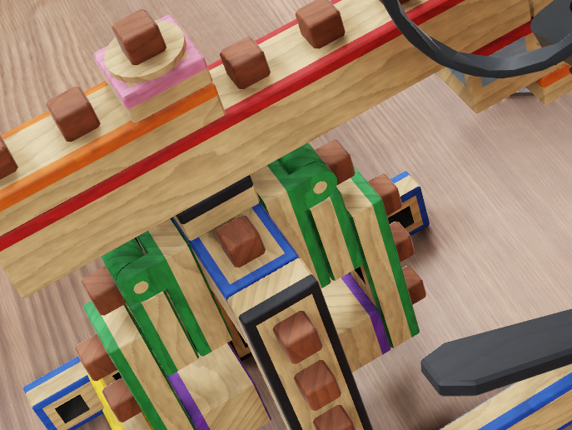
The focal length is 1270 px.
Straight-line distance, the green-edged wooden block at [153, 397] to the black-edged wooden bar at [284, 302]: 0.102 m.
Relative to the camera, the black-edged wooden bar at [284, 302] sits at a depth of 0.459 m.
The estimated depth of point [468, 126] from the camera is 0.718 m.
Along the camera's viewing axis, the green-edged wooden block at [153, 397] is 0.533 m out.
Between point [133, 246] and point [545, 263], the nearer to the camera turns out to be point [133, 246].
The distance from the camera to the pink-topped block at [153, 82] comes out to 0.435 m.
